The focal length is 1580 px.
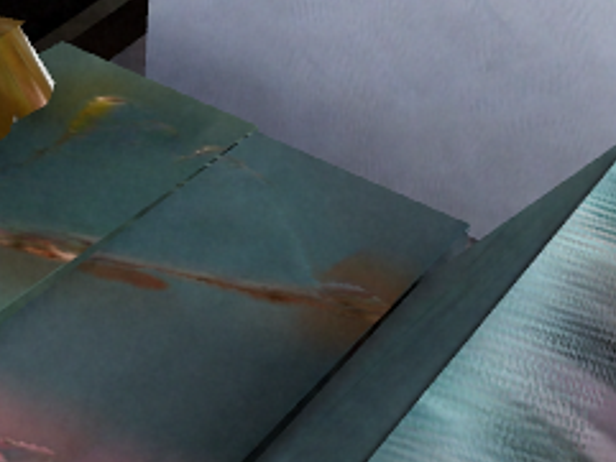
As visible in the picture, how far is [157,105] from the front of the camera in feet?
1.922

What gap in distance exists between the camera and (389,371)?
0.409 metres

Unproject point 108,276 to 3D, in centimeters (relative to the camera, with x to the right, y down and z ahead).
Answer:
(-6.2, 1.5, 50.4)

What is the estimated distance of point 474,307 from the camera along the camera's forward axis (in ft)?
1.302

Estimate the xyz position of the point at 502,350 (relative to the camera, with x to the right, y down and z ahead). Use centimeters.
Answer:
(4.5, 2.8, 36.8)

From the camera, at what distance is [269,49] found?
674 millimetres

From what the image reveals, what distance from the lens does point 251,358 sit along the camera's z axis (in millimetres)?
480

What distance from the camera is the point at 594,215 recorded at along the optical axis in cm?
41.4

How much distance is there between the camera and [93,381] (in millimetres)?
465

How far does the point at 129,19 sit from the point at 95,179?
0.388 metres

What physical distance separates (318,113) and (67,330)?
0.222 metres

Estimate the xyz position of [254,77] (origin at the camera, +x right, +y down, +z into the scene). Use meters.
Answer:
(-0.023, -0.066, 0.687)

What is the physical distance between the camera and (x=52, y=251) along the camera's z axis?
19.92 inches

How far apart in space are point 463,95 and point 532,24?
47 millimetres

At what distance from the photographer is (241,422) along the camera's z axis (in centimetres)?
45.7
